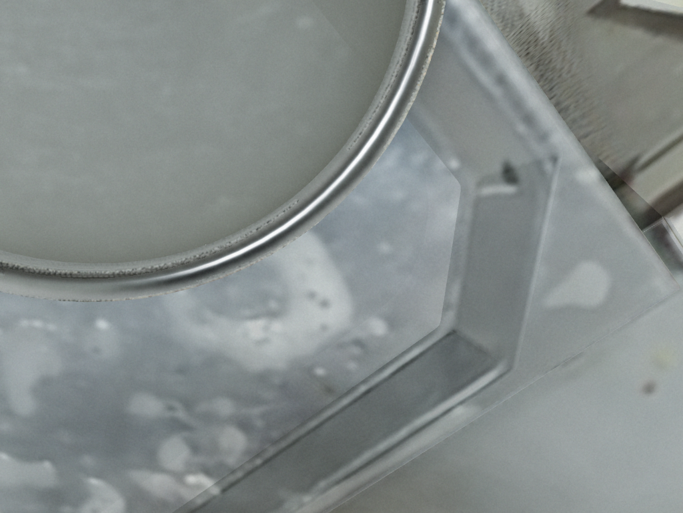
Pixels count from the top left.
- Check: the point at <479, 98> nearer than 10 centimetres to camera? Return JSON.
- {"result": false}
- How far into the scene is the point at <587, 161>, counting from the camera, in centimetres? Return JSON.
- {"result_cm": 19.7}
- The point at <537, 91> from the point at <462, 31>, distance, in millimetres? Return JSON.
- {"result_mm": 28}
